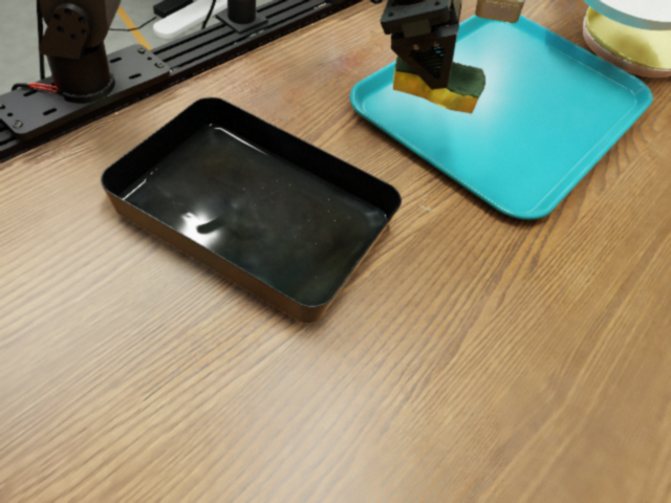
**Say the depth of the black tray at (282, 235).**
It's 584 millimeters away.

**If I'm looking through this camera, how far away is pixel (626, 112)?**
About 816 millimeters.

**Please tell me whether pixel (619, 151) or the pinkish white plate at (607, 53) is farther from the camera.**
I think the pinkish white plate at (607, 53).

**Which has more distance from the camera: pixel (137, 254) or pixel (464, 29)?**
Pixel (464, 29) is farther.

**Report the depth value at pixel (511, 433).**
Roughly 495 millimeters from the viewpoint.

**At what distance from the camera does pixel (526, 428) appear?**
Approximately 500 millimeters.

**Camera distance of pixel (127, 159)?**
It's roughly 577 millimeters from the lens.

**Please give distance of the pinkish white plate at (607, 53) from pixel (137, 254).**
approx 775 millimeters

